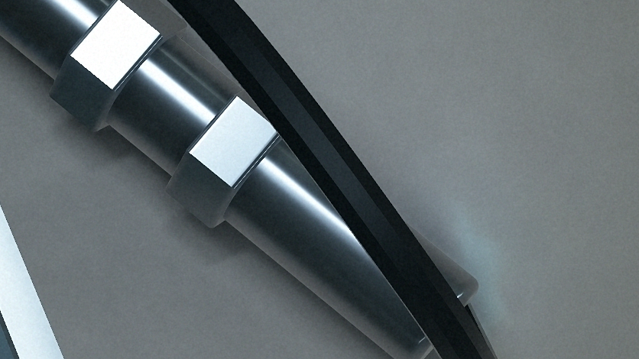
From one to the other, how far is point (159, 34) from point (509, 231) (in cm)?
7.7

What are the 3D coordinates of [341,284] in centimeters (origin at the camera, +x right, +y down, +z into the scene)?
(0.4, 1.9, 56.1)

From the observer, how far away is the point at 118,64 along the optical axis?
56.4 cm

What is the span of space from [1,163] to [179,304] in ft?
0.140

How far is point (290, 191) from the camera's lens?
1.842ft

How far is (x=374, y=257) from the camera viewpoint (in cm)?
50.1

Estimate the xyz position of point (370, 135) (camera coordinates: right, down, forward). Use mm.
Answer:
(10, -8, 587)

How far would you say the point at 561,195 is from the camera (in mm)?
586

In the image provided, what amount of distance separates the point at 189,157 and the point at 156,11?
3.0cm

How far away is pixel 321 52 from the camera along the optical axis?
1.936 ft

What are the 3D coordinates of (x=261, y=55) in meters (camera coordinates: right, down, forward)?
(-0.009, -0.019, 0.485)

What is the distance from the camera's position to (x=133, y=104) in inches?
22.28

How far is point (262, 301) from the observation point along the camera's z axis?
58.1 centimetres

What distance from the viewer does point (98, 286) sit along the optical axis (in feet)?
1.904

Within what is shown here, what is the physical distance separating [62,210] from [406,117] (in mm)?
67

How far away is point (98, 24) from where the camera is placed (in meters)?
0.565
